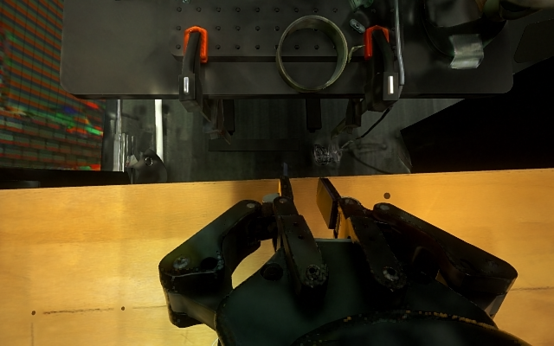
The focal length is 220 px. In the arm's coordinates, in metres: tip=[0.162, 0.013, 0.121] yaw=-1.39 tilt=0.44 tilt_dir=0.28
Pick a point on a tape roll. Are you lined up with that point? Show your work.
Tape roll: at (315, 23)
Spot straight below the gripper: (292, 188)
Error right in the image ≈ 0.022 m
Error up in the image ≈ 0.199 m
Image right, in the arm's axes = (cos(yaw), sin(yaw)) = (cos(-1.39), sin(-1.39)) = (0.180, -0.984)
Image up, in the arm's axes = (-sin(yaw), cos(yaw)) = (0.984, 0.180)
Move = error right * image right + error up * image up = 0.022 * (0.180, -0.984) + 0.199 * (0.984, 0.180) = (0.200, 0.014) m
Goal = tip + move = (0.162, 0.013) + (0.200, 0.014) = (0.362, 0.027) m
Length of the move = sqrt(0.200^2 + 0.014^2) = 0.200 m
Lined up (within 0.02 m)? 0.200 >= 0.02, so no
